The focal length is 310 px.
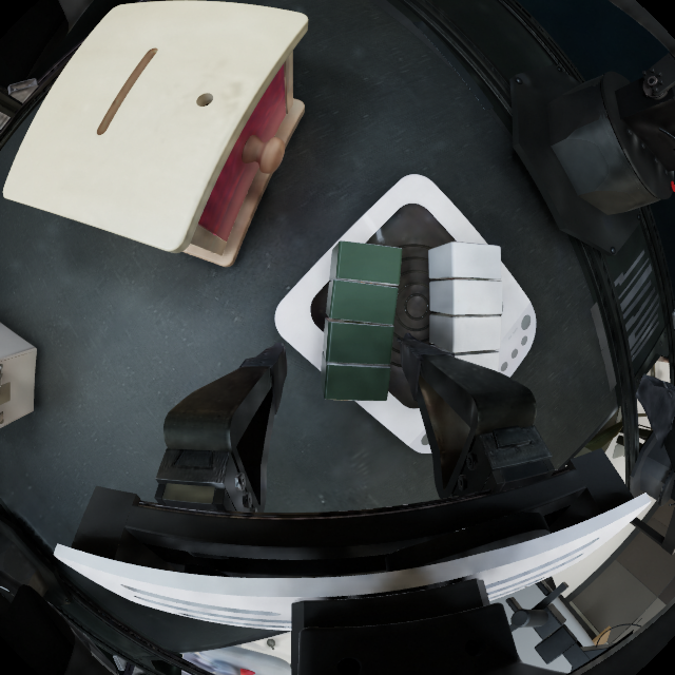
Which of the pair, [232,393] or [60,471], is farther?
[60,471]

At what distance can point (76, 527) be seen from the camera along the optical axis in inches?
9.31

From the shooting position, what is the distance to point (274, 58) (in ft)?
0.35

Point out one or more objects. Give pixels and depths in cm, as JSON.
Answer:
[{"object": "green sushi roll block", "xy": [358, 380], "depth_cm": 17.1}, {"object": "white sushi slice", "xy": [459, 335], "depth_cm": 17.4}, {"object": "wooden box", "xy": [139, 69], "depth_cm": 9.9}, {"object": "green sushi slice", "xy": [360, 304], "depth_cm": 16.5}]

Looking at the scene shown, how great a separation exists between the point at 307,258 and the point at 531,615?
428 mm

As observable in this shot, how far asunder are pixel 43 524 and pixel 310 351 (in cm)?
45.9

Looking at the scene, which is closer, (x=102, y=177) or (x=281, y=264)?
(x=102, y=177)

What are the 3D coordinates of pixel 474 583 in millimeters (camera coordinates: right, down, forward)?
(20, 36, 32)

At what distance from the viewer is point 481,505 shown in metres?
0.06

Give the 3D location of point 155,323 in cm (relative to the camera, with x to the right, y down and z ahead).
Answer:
(-14.7, -1.2, 22.1)

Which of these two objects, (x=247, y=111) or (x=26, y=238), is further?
(x=26, y=238)

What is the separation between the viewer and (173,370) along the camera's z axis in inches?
8.99

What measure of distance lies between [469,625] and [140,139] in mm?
188

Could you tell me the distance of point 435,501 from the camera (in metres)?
0.07

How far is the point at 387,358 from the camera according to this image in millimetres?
171

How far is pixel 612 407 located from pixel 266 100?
50.1 centimetres

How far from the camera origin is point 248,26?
100mm

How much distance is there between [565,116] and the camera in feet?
0.55
